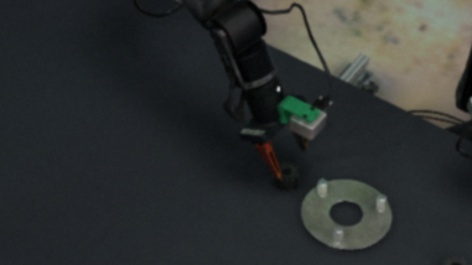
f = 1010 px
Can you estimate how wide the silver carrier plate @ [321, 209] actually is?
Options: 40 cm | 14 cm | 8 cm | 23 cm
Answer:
14 cm
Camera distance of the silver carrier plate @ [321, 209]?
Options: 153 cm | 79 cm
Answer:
153 cm
